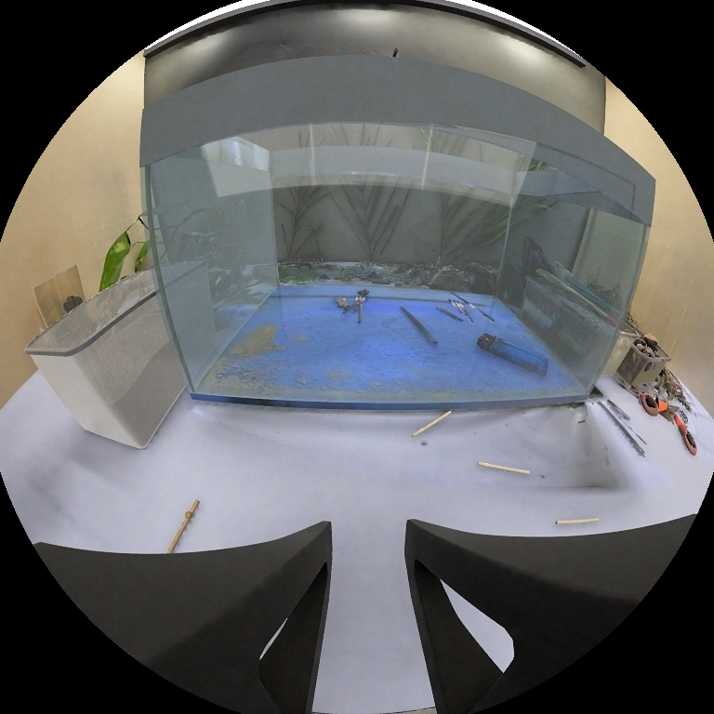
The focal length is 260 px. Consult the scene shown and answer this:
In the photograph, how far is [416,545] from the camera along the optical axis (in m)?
0.05

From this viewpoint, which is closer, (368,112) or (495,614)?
(495,614)

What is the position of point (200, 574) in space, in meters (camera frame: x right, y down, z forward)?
(-0.017, 0.023, 0.017)

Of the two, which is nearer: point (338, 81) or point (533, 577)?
point (533, 577)

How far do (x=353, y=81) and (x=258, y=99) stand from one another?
49 millimetres

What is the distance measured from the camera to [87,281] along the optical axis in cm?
31.2

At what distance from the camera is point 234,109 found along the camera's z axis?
0.08 metres

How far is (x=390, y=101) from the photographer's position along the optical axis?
0.08 metres

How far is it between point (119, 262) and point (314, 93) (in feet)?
1.64

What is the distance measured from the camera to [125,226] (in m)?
0.39

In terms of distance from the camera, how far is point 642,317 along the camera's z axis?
0.32 m

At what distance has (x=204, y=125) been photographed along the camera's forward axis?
83mm

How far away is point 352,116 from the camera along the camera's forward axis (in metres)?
0.09

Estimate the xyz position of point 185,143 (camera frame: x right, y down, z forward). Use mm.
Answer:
(-97, -121, 87)

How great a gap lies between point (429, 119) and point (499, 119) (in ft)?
0.14

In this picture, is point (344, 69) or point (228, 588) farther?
point (344, 69)
